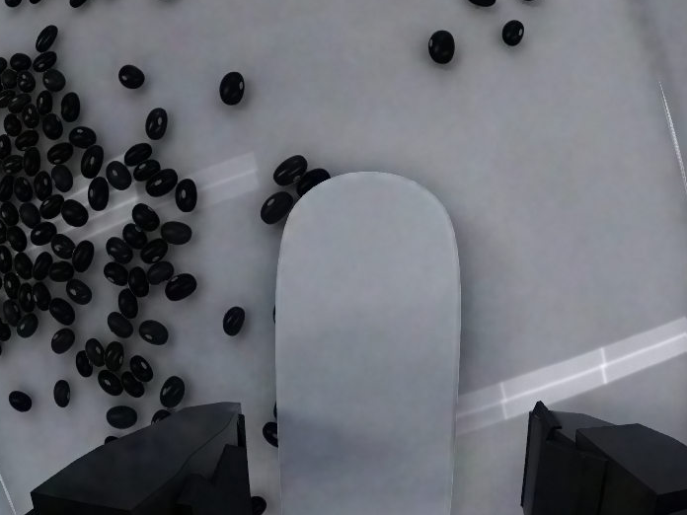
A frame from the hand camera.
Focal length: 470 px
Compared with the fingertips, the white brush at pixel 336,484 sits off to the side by 0.010 m left.
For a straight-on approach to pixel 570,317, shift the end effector 0.048 m right and 0.025 m up.
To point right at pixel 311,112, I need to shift 0.018 m left and 0.077 m up.
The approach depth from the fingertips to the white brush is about 0.006 m.
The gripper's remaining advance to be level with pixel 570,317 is 0.033 m.
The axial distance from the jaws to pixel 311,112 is 0.033 m.
